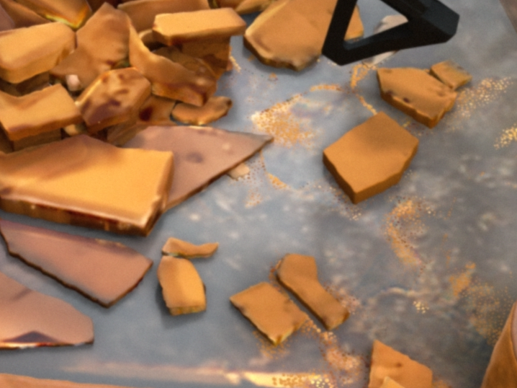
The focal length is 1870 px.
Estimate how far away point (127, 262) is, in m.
1.02
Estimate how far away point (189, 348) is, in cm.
98.9
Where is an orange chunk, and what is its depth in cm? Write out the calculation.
Pixel: (194, 28)
Endpoints: (151, 31), (244, 22)
Apparent size = sqrt((244 - 151)^2 + (31 - 22)^2) = 93 px
Actual size: about 5.4 cm
Depth = focal length * actual size / apparent size = 1870 * 5.4 / 93 = 108.6 cm
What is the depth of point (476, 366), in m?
0.99
